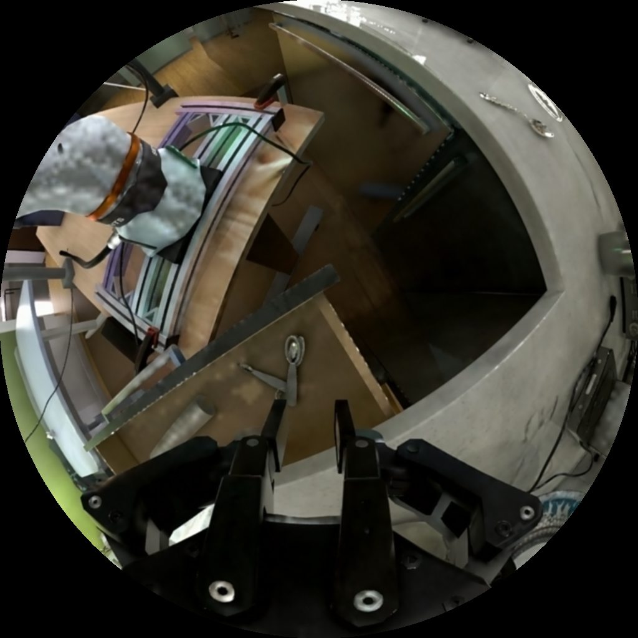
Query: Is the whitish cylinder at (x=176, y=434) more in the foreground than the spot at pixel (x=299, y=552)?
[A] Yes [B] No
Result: B
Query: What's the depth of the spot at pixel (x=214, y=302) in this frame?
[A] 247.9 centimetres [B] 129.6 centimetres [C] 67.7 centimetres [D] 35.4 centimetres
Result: D
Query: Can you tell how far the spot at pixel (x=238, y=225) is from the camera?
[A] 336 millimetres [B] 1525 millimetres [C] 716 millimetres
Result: A
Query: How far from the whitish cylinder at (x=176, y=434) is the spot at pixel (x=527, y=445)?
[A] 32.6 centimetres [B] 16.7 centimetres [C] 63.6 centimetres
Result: C
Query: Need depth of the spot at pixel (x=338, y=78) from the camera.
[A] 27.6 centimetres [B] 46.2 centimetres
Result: A
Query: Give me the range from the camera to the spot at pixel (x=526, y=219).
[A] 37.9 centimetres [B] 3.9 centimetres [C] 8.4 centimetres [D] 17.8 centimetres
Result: D
